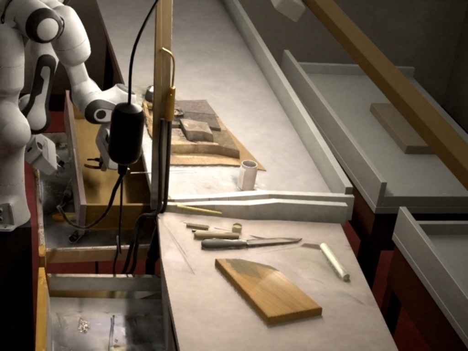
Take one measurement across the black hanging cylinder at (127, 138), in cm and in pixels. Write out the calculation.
Real span ≈ 8.5 cm
Endpoints: (109, 137), (142, 140)
Span in the image = sqrt((142 - 109)^2 + (140 - 137)^2) = 33 px
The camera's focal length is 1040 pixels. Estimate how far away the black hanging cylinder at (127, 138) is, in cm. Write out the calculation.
Depth = focal length * real span / span in the image = 1040 * 8.5 / 33 = 267.9 cm
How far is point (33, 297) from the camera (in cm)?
426.9
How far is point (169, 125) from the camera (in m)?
2.94
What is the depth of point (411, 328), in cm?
445.3
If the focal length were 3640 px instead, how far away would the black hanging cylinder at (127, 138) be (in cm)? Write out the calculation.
Depth = focal length * real span / span in the image = 3640 * 8.5 / 33 = 937.6 cm
